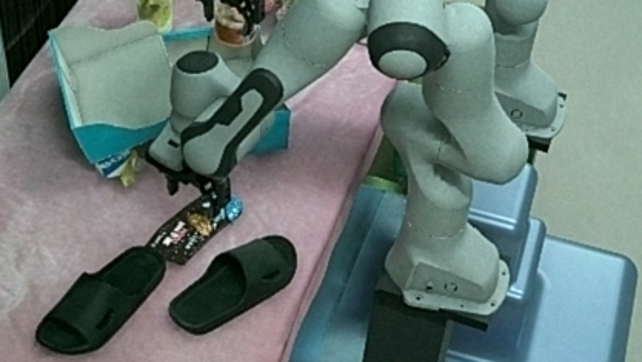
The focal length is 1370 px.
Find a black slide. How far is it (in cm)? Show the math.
Position in the image: (220, 282)
Endpoints: (216, 255), (249, 310)
Span in the image = sqrt((249 - 216)^2 + (310 - 255)^2) = 64 px
Physical span: about 11.2 cm
Distance = focal length * physical span / span in the image = 1370 * 11.2 / 64 = 239.7 cm
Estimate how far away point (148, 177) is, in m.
2.59
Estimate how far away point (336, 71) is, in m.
2.87
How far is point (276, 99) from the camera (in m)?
2.05
